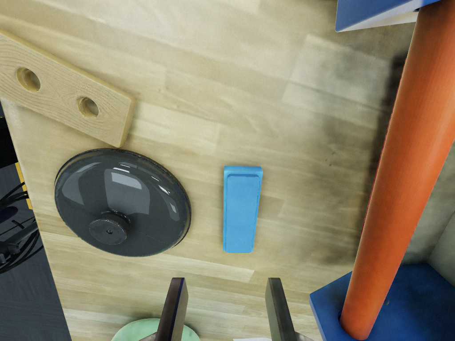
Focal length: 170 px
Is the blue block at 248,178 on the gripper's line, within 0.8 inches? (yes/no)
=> no
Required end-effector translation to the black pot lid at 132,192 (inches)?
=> left 3.0 inches, up 1.1 inches, forward 2.2 inches
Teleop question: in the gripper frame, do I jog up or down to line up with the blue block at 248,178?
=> up
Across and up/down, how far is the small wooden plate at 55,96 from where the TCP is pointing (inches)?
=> left 4.5 inches, up 3.9 inches
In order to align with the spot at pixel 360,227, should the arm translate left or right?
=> right
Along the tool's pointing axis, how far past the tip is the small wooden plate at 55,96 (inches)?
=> 2.5 inches
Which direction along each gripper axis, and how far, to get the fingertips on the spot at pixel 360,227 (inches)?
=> right 5.4 inches, down 1.1 inches, forward 2.7 inches
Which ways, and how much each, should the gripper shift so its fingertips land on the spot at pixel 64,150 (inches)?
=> left 5.3 inches, up 2.2 inches, forward 2.9 inches
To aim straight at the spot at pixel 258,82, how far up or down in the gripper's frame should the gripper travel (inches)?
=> up 4.2 inches
